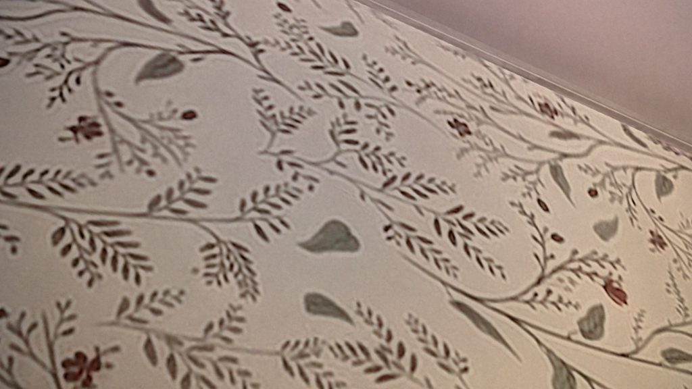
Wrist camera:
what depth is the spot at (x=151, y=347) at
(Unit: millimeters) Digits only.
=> 295
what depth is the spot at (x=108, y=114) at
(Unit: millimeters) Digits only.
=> 358
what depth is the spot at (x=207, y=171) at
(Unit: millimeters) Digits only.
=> 363
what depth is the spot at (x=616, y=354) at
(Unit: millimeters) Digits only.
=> 412
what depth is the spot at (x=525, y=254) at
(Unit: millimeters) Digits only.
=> 430
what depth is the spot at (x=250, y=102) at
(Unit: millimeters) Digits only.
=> 407
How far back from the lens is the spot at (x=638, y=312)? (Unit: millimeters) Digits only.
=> 444
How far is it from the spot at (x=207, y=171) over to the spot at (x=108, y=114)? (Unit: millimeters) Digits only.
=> 50
